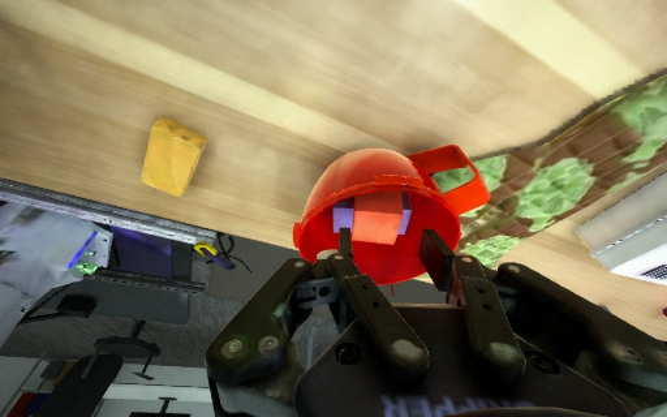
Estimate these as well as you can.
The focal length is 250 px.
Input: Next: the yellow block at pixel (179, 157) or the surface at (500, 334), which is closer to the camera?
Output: surface at (500, 334)
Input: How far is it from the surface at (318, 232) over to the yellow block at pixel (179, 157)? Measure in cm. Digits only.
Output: 14.8
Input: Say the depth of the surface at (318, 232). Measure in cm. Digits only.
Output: 27.0
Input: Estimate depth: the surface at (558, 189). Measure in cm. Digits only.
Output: 25.8
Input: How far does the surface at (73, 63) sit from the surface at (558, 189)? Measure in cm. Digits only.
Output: 43.8
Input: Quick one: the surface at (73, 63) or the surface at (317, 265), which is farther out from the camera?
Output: surface at (73, 63)
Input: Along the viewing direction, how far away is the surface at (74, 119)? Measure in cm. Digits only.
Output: 22.0
